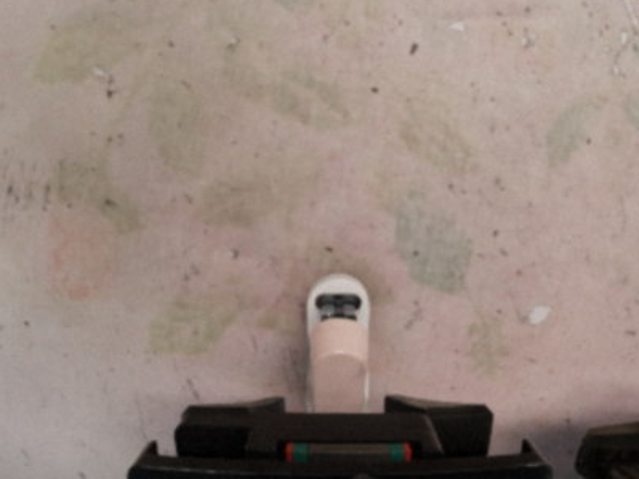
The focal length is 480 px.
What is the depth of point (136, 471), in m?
0.100
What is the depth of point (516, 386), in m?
0.232
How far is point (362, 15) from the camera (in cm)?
16.7
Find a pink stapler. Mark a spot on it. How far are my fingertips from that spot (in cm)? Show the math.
Where the fingertips would meet: at (336, 410), depth: about 20.4 cm
Pink stapler: at (330, 340), depth: about 16.7 cm
Ahead = object depth - fingertip depth = 16.7 - 20.4 = -3.7 cm
Right of the fingertips: about -0.2 cm
Down from the fingertips: about -3.4 cm
Total distance = sqrt(ahead^2 + right^2 + down^2) = sqrt((-3.7)^2 + (-0.2)^2 + (-3.4)^2) = 5.0 cm
